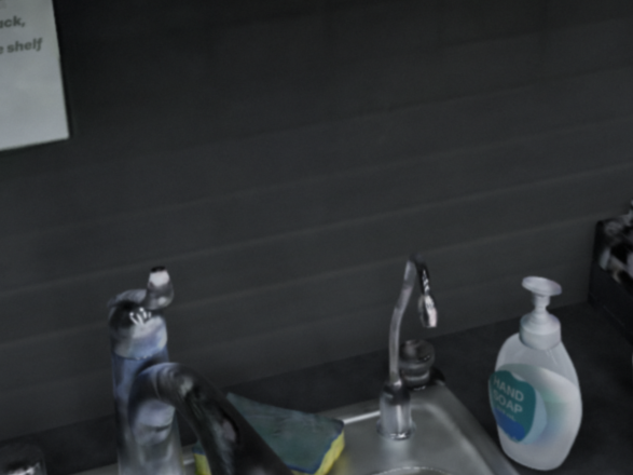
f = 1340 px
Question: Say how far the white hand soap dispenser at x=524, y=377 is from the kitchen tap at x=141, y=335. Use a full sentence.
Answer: The segment joining the white hand soap dispenser at x=524, y=377 and the kitchen tap at x=141, y=335 has a length of 301 mm.

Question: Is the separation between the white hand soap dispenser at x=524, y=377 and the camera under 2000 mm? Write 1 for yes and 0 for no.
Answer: 1

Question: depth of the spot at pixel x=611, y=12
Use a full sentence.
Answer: In camera coordinates, the spot at pixel x=611, y=12 has a depth of 1151 mm.

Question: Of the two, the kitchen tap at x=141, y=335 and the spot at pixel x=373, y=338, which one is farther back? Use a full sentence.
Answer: Between the kitchen tap at x=141, y=335 and the spot at pixel x=373, y=338, the greater distance from the camera belongs to the spot at pixel x=373, y=338.

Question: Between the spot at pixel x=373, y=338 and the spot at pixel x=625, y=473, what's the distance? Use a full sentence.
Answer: The spot at pixel x=625, y=473 lies at a distance from the spot at pixel x=373, y=338 of about 268 mm.

